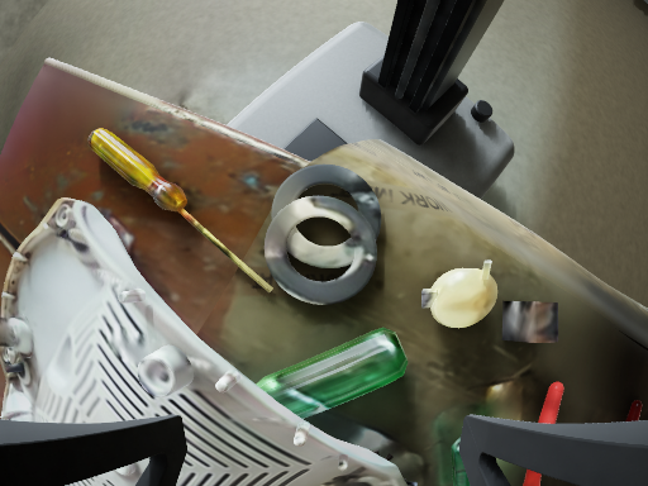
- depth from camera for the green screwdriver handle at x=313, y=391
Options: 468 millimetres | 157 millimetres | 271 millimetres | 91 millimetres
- 157 millimetres
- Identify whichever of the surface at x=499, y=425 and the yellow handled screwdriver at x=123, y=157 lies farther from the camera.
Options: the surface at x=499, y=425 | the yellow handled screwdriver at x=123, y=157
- the yellow handled screwdriver at x=123, y=157
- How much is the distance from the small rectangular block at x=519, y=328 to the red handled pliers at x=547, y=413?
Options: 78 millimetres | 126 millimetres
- 78 millimetres
